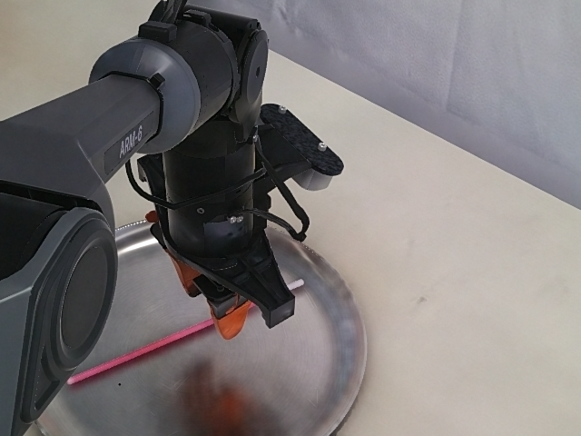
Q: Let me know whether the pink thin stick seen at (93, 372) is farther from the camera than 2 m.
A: no
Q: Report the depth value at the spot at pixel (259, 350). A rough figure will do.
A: It's about 0.80 m away.
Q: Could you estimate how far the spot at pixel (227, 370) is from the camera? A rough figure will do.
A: Somewhere near 0.79 m.
